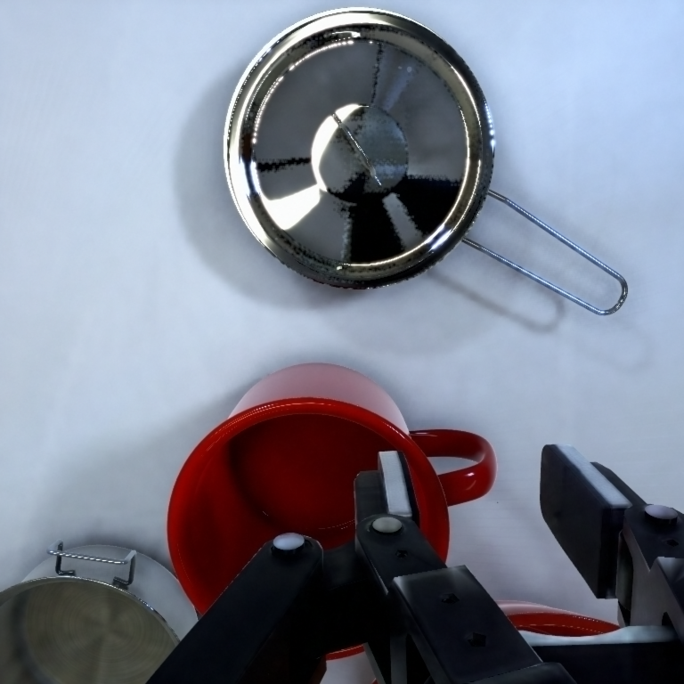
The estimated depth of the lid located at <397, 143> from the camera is 22 cm.
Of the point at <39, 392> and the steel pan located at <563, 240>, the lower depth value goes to the steel pan located at <563, 240>.
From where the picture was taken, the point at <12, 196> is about 25 cm away.
